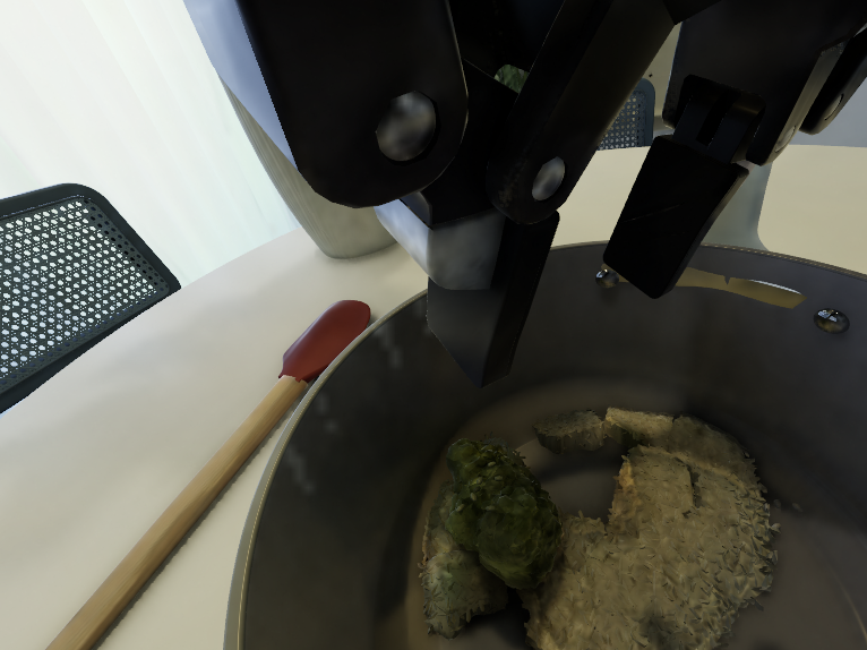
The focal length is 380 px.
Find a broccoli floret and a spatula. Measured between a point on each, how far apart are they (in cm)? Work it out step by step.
Broccoli floret: at (530, 538), depth ≈ 13.9 cm
Spatula: at (104, 608), depth ≈ 18.0 cm
Difference in the image plane ≈ 20.4 cm
Depth difference = 18.0 - 13.9 = 4.1 cm
Straight-line distance = √(difference in the image plane² + depth difference²) = √(20.4² + 4.1²) = 20.8 cm
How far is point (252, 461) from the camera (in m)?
0.248
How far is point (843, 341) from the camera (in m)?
0.141
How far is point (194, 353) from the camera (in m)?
0.356
